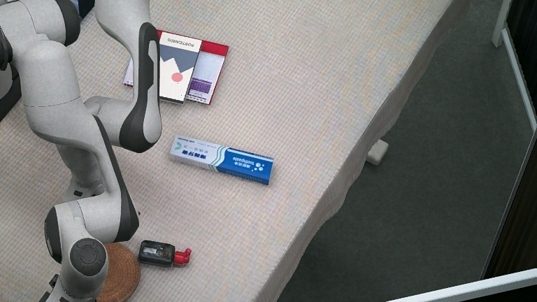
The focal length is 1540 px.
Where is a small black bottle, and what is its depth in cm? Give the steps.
Position in the image: (149, 250)
Edge pixels: (139, 251), (174, 257)
Span in the image = √((174 − 139)² + (257 − 251)²) = 36 px
True span ≈ 7.7 cm
Distance from the camera = focal length × true span / span in the image = 1540 × 7.7 / 36 = 329.4 cm
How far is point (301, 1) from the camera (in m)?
3.664
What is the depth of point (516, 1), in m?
4.280
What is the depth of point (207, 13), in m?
3.635
